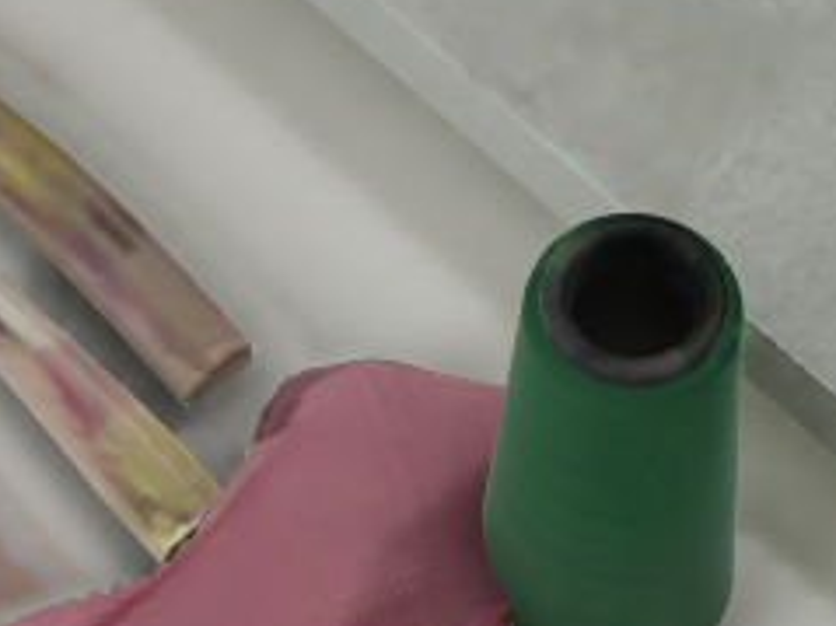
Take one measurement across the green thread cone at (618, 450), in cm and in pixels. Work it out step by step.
True size ≈ 4.3 cm
Edges: (493, 445), (737, 455)
Size in the image = sqrt((737 - 493)^2 + (455 - 445)^2) = 244 px
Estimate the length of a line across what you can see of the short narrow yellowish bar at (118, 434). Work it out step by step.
True size ≈ 1.6 cm
Edges: (80, 468), (146, 410)
Size in the image = sqrt((146 - 80)^2 + (468 - 410)^2) = 88 px
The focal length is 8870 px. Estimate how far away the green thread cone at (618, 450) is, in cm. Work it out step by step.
Depth = focal length * true size / size in the image = 8870 * 4.3 / 244 = 156.3 cm
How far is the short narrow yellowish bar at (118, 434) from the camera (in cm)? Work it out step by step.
Depth = focal length * true size / size in the image = 8870 * 1.6 / 88 = 161.3 cm
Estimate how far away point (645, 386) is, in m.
1.51
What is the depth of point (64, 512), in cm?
161.2
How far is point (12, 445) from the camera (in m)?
1.62
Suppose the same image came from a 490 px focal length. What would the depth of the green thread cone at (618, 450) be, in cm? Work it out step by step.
Depth = focal length * true size / size in the image = 490 * 4.3 / 244 = 8.6 cm
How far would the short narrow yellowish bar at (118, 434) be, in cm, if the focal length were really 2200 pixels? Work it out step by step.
Depth = focal length * true size / size in the image = 2200 * 1.6 / 88 = 40.0 cm
